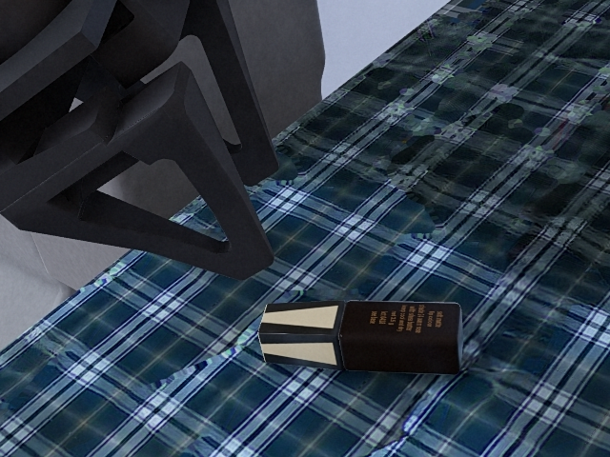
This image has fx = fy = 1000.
Operator: Is point (237, 438) at less than 23 in from the camera?
a) Yes b) No
Robot: a
Operator: Estimate the real-world distance between point (569, 73) and point (385, 403).
a) 9 in b) 26 in c) 15 in
Robot: a
Operator: Compute the depth of point (569, 73) in camera coordinates.
a) 11 in b) 19 in
Robot: b
Operator: What's the range from the camera to point (385, 403)?
a) 4 in b) 25 in c) 14 in d) 8 in
Robot: c
Operator: closer one? point (45, 93) / point (204, 333)
a) point (45, 93) b) point (204, 333)
Robot: a
Operator: I need the actual distance from point (602, 313) to point (45, 93), not the on-screen one.
a) 27 in b) 8 in c) 15 in d) 49 in
Robot: b
Operator: Please report the distance between the lens and point (86, 431).
a) 43 in b) 14 in c) 25 in d) 8 in
Robot: b
